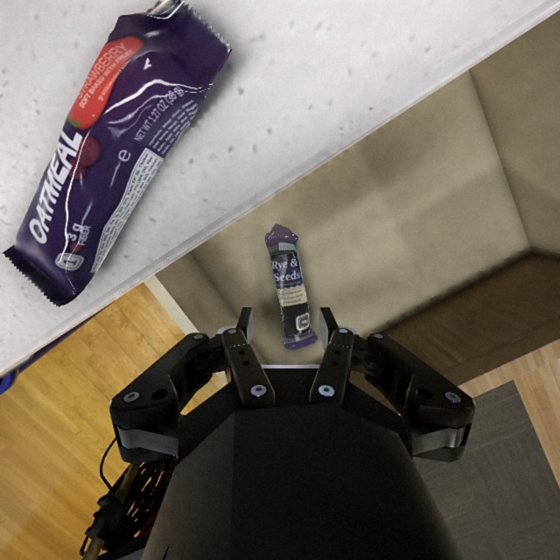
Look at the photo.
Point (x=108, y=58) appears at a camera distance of 10.2 cm.
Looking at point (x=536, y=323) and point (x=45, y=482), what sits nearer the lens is point (x=536, y=323).
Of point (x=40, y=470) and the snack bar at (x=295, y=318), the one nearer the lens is the snack bar at (x=295, y=318).
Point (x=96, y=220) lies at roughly 12.1 cm from the camera.
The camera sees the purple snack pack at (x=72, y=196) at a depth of 11.1 cm.
